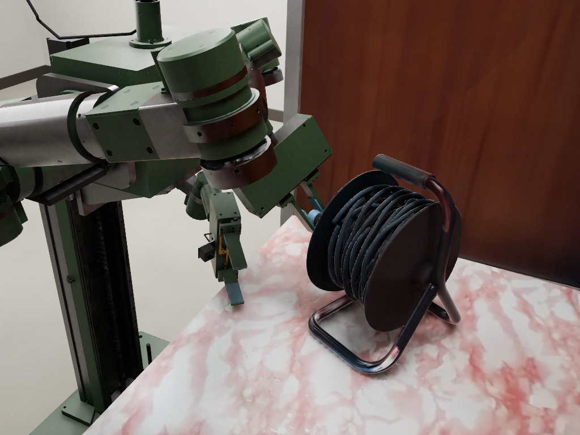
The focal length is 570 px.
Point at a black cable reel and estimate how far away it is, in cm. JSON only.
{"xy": [399, 277], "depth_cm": 84.5}
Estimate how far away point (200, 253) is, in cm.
102.3
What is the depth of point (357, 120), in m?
1.237
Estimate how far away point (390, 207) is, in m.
0.858
